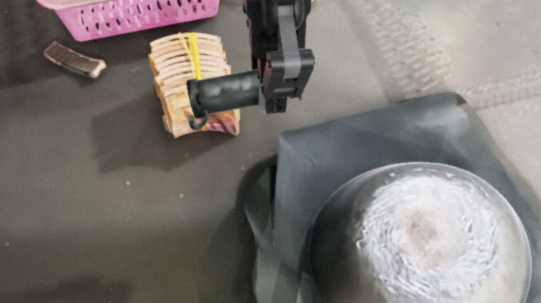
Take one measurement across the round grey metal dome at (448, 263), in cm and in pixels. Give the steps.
Physical size: about 19.3 cm
Endpoints: (309, 263), (531, 263)
Size in pixels = 531 - 309 = 222 px
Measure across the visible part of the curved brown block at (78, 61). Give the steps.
Physical size: about 6.5 cm
Endpoints: (46, 48), (100, 71)
Size in pixels = sqrt((100 - 46)^2 + (71 - 48)^2) = 59 px
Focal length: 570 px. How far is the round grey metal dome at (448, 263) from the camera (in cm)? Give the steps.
Distance from the camera = focal length * physical size / size in pixels = 570 * 19.3 / 222 = 49.6 cm
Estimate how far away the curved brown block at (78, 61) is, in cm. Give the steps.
Distance from the camera = focal length * physical size / size in pixels = 570 * 6.5 / 59 = 62.8 cm
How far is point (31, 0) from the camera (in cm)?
66.2
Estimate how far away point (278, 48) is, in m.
0.335
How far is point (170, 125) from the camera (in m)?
0.565
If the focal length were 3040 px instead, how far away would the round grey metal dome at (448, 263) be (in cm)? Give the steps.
Distance from the camera = focal length * physical size / size in pixels = 3040 * 19.3 / 222 = 264.3 cm
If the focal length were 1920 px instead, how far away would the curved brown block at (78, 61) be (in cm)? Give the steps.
Distance from the camera = focal length * physical size / size in pixels = 1920 * 6.5 / 59 = 211.5 cm
